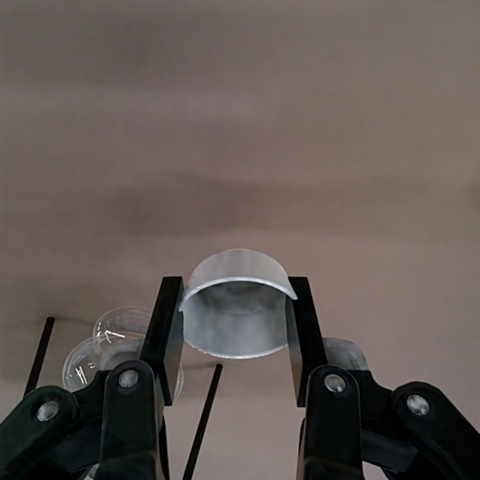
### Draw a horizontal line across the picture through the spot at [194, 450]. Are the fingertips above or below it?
above

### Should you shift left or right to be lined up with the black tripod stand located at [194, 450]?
left

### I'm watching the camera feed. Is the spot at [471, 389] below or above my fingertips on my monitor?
below

